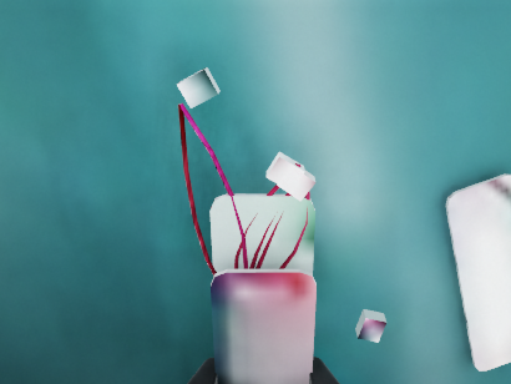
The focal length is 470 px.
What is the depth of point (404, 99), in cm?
10.8
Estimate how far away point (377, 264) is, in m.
0.123
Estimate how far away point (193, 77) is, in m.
0.076
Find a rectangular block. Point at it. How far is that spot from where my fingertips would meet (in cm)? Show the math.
Where the fingertips would meet: pixel (263, 379), depth ≈ 10.5 cm
Rectangular block: pixel (257, 350), depth ≈ 9.1 cm
Ahead = object depth − fingertip depth = 9.1 − 10.5 = -1.4 cm
Right of the fingertips ≈ -0.1 cm
Down from the fingertips ≈ -1.1 cm
Distance = √(ahead² + right² + down²) = √((-1.4)² + (-0.1)² + (-1.1)²) = 1.8 cm
